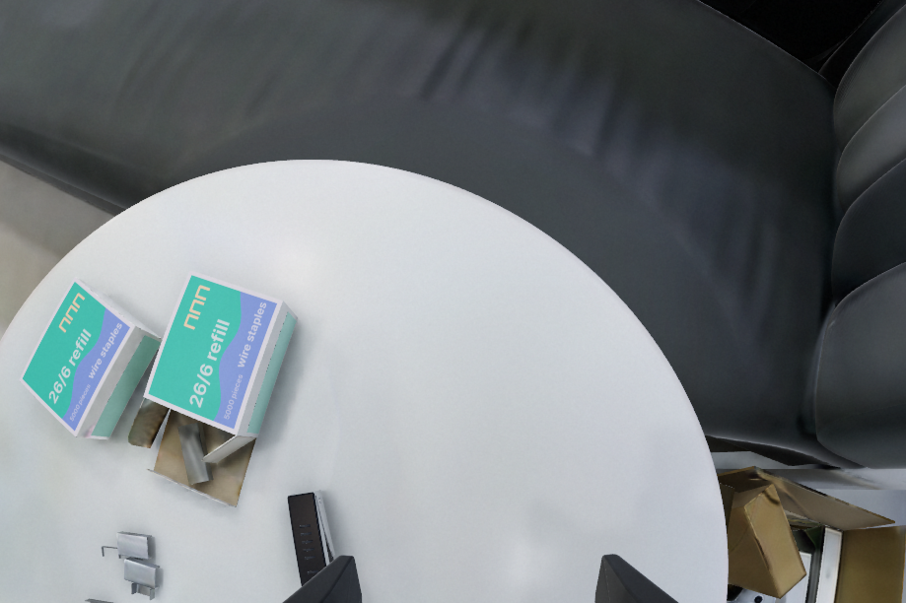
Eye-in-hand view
**What is the lateral distance, with direction, from the gripper tips to the closed staple box at x=90, y=379?**
193 mm left

**Teleop check — nudging the hand 57 mm forward, would it still be short of the closed staple box at x=90, y=379?**
yes

**How far is the black stapler beyond where the jaws currently end, along the gripper axis?**
103 mm

**right of the claw: the black stapler?**
no

**I'd like the distance from the camera to the open staple box at x=232, y=358.**
218 mm

**What is the remaining forward travel for the fingers to reach the spot at x=769, y=353?**
300 mm

**What is the current distance between the fingertips and the spot at x=735, y=406?**
386 mm

